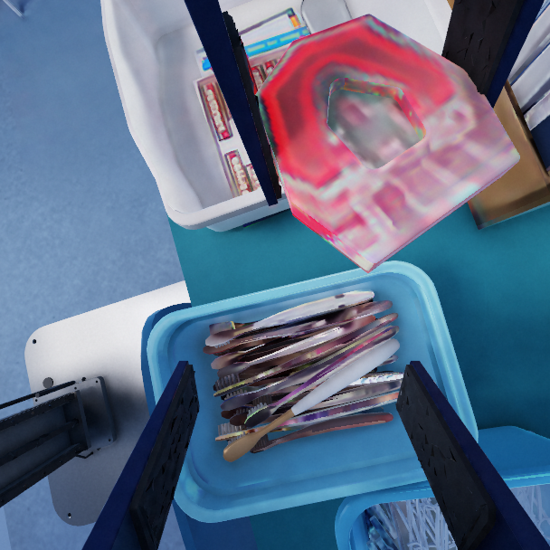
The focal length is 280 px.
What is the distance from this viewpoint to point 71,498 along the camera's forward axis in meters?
0.735

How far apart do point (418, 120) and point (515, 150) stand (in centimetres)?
2.9

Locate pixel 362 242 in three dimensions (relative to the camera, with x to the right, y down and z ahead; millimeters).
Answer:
(26, -9, 83)

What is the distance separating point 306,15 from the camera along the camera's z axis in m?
0.356

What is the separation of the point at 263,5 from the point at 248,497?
55.0 centimetres

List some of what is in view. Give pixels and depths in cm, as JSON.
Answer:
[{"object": "red dental model", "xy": [350, 161], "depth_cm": 9.0}]

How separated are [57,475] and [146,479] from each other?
0.966m

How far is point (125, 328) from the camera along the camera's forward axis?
760mm

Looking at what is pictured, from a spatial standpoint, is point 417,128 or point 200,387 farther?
point 200,387

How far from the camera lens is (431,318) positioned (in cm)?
21.3

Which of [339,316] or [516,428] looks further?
[516,428]

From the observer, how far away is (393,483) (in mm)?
201

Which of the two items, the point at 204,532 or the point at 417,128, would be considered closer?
the point at 417,128

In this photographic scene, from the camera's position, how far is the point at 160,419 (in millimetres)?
93

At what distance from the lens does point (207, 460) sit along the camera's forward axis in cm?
25.0

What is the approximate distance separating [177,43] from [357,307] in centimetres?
41.7

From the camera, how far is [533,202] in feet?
0.798

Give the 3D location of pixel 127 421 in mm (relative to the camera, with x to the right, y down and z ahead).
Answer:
(-378, 375, 738)
